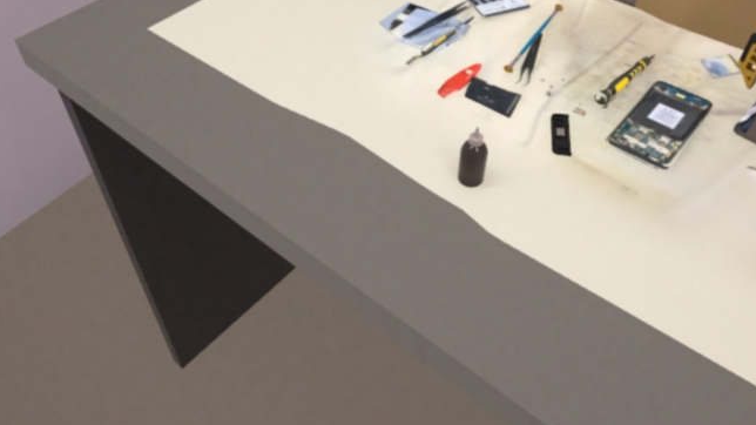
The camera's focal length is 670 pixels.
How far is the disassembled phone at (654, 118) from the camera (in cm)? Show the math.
True span ≈ 7.4 cm
Endpoints: (635, 105), (688, 142)
Apparent span = sqrt((688 - 635)^2 + (142 - 105)^2) = 65 px
Distance = focal length * true span / apparent span = 670 * 7.4 / 65 = 76.3 cm
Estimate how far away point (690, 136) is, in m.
0.747
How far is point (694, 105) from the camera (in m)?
0.785
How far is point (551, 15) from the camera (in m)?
0.920
